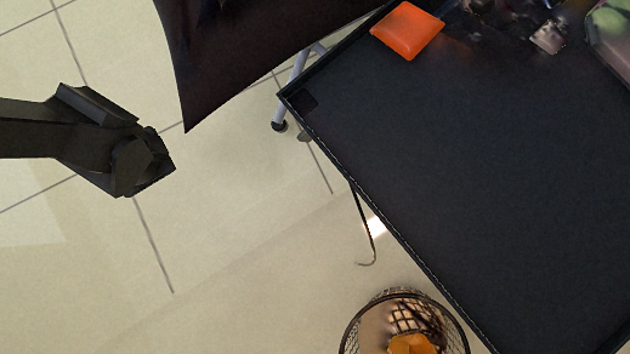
I'd like to know the width of the orange sponge block. Reply in plain English. I'd say 46 mm.
Find the distance between the orange wrapper at column 420, row 350 and the orange sponge block at column 406, row 32. Reply in plain English. Best guess: 909 mm.
Which has more distance from the camera: the orange wrapper or the orange sponge block? Reply in plain English. The orange wrapper is deeper.
